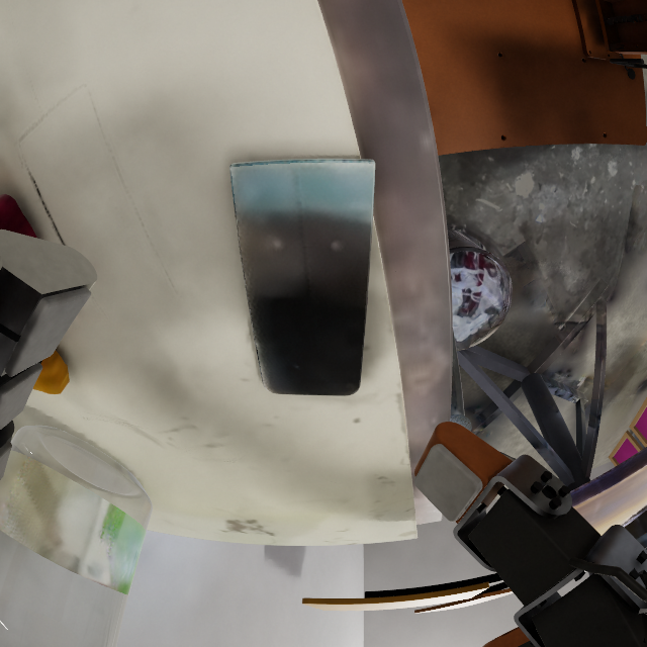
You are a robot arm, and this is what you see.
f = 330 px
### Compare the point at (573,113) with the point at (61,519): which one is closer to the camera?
The point at (61,519)

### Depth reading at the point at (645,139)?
43.9 centimeters

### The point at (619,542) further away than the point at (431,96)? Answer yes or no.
No

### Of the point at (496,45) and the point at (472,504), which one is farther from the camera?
The point at (496,45)

